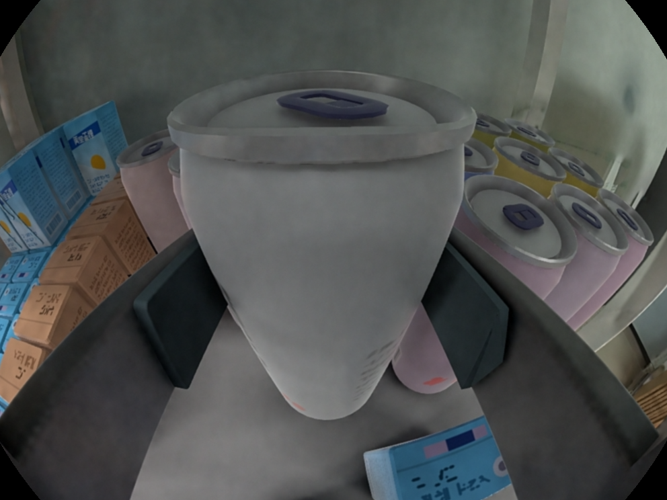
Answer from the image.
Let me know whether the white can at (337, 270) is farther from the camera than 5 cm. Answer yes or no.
No.
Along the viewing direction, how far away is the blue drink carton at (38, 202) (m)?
0.125 m.
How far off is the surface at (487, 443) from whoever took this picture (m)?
0.071 m.
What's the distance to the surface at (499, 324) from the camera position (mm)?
34 mm.
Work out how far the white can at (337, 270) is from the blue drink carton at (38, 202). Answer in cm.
27.9 cm.
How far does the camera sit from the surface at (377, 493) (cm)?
9.6 cm.
